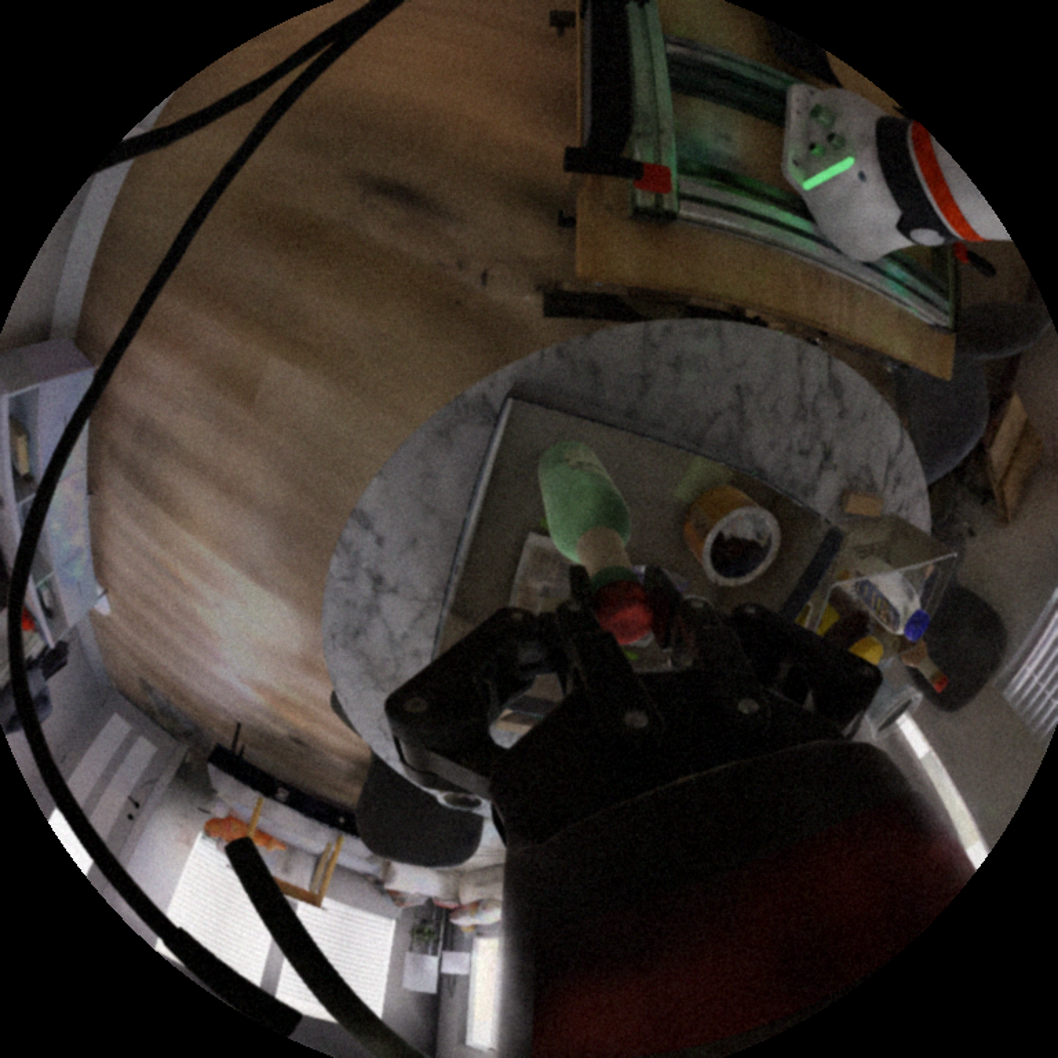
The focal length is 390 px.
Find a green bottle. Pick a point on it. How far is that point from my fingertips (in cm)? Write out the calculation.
Where the fingertips would meet: pixel (613, 585), depth ≈ 16.9 cm
Green bottle: pixel (569, 499), depth ≈ 21.3 cm
Forward = object depth - fingertip depth = 21.3 - 16.9 = 4.4 cm
Right of the fingertips ≈ -1.5 cm
Down from the fingertips ≈ -4.1 cm
Straight-line distance = √(forward² + right² + down²) = √(4.4² + (-1.5)² + (-4.1)²) = 6.2 cm
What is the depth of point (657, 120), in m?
0.198
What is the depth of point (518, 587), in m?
0.404
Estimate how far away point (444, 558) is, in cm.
40.4
